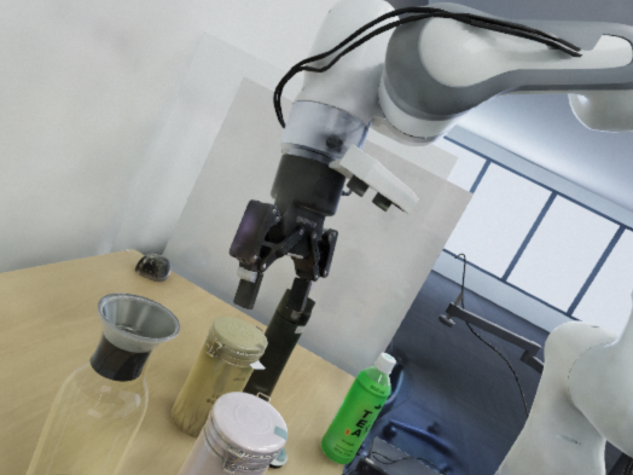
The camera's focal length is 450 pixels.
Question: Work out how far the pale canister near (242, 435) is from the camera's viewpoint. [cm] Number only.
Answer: 49.3

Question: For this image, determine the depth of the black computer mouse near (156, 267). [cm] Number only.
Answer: 113.1

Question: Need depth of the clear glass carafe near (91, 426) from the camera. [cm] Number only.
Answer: 44.3

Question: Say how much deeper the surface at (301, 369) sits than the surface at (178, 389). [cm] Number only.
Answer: 27.1

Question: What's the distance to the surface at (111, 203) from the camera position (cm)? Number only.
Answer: 126.0

